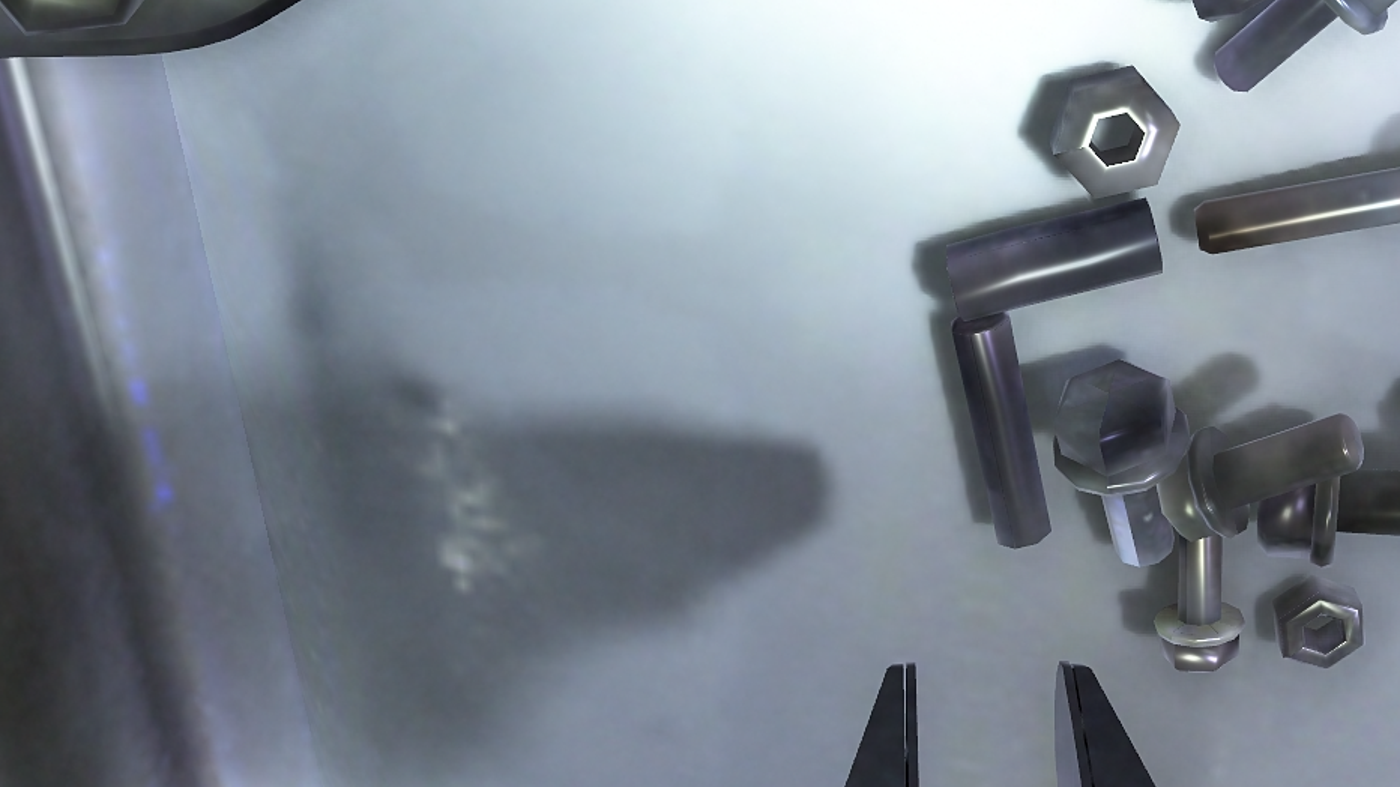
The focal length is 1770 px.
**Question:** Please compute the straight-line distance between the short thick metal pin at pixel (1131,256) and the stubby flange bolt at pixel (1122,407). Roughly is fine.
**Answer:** 1 centimetre

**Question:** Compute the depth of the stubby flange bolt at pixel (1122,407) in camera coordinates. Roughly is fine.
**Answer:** 13 centimetres

